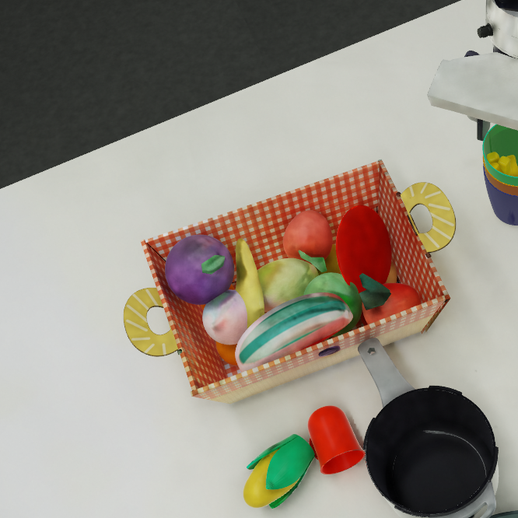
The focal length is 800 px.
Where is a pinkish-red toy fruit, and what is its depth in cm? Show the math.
Position in the image: (316, 236)
Edge pixels: (284, 233), (331, 244)
Size in pixels = √((331 - 284)² + (244 - 233)²) = 48 px
Actual size ≈ 5.1 cm
Depth = focal length × actual size / size in pixels = 800 × 5.1 / 48 = 85.0 cm
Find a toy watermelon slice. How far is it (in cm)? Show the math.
Position in the image: (275, 330)
Edge pixels: (235, 347), (347, 305)
Size in pixels = √((347 - 235)² + (347 - 305)²) = 120 px
Actual size ≈ 11.5 cm
Depth = focal length × actual size / size in pixels = 800 × 11.5 / 120 = 76.7 cm
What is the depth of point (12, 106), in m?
2.177
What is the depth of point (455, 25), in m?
1.071
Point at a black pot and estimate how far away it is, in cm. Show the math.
Position in the image: (432, 430)
Edge pixels: (364, 439), (492, 432)
Size in pixels = √((492 - 364)² + (439 - 432)²) = 128 px
Actual size ≈ 11.4 cm
Depth = focal length × actual size / size in pixels = 800 × 11.4 / 128 = 71.2 cm
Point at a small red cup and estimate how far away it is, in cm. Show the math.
Position in the image: (340, 450)
Edge pixels: (316, 409), (346, 469)
Size in pixels = √((346 - 316)² + (469 - 409)²) = 67 px
Actual size ≈ 6.6 cm
Depth = focal length × actual size / size in pixels = 800 × 6.6 / 67 = 78.8 cm
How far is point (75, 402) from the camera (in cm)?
85.6
